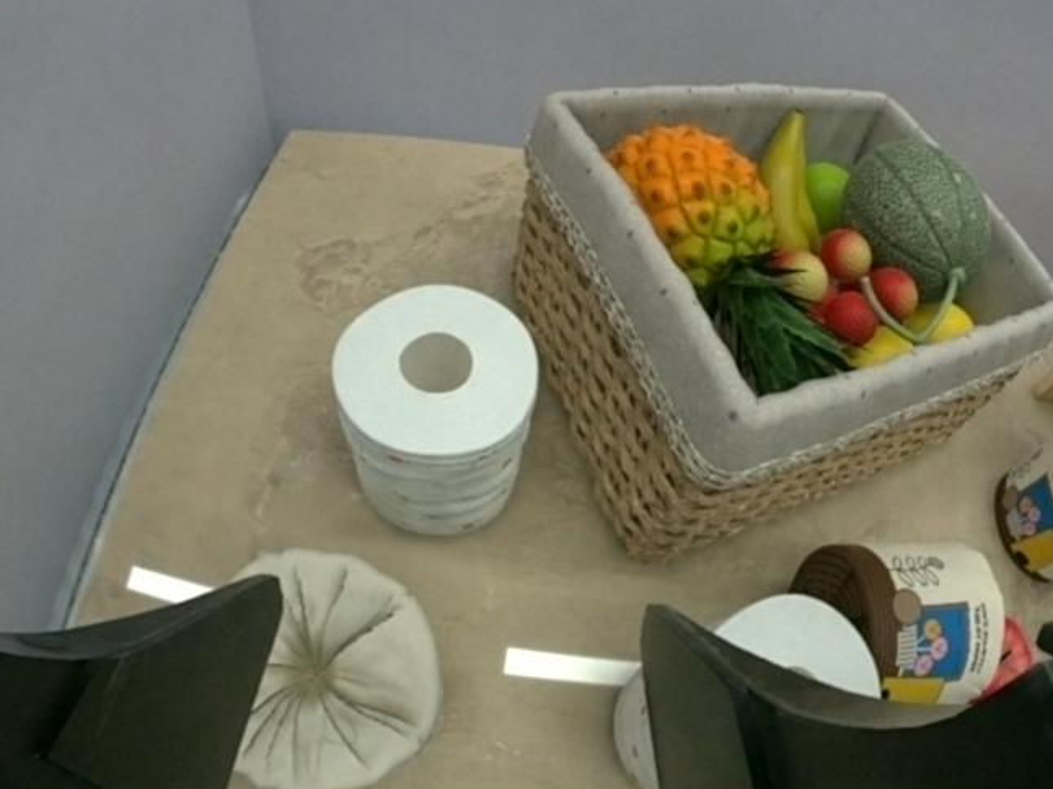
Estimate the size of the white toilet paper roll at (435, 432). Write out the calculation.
Physical size ≈ 15.3 cm
Opposite edges: (435, 285), (435, 534)
Size in the image = 534 - 285 = 249 px
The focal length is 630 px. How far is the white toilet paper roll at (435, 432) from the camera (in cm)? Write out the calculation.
Distance = focal length × physical size / size in the image = 630 × 15.3 / 249 = 38.7 cm
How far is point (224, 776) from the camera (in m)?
0.108
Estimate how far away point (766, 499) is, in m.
0.343
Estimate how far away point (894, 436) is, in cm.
34.0
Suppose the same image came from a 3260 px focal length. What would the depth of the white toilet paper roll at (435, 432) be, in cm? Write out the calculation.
Distance = focal length × physical size / size in the image = 3260 × 15.3 / 249 = 200.3 cm
